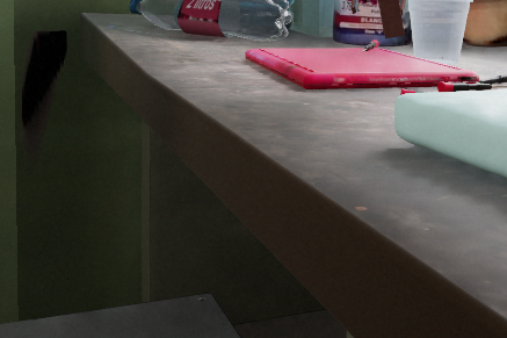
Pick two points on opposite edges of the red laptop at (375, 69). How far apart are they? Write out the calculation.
True size ≈ 28.4 cm
Edge pixels: (265, 69), (465, 69)
Size in pixels = 465 - 265 = 200 px
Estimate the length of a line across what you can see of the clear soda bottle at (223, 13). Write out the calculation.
True size ≈ 31.8 cm
Edge pixels: (138, 6), (291, 19)
Size in pixels = √((291 - 138)² + (19 - 6)²) = 154 px
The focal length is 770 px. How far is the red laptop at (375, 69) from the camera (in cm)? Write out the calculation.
Depth = focal length · true size / size in pixels = 770 · 28.4 / 200 = 109.3 cm
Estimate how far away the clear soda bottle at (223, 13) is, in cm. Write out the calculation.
Depth = focal length · true size / size in pixels = 770 · 31.8 / 154 = 159.0 cm
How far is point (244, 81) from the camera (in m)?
1.014
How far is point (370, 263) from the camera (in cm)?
42.2
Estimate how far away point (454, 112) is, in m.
0.571
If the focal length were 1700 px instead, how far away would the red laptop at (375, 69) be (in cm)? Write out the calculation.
Depth = focal length · true size / size in pixels = 1700 · 28.4 / 200 = 241.4 cm
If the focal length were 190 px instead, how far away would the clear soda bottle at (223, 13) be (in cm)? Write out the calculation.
Depth = focal length · true size / size in pixels = 190 · 31.8 / 154 = 39.2 cm
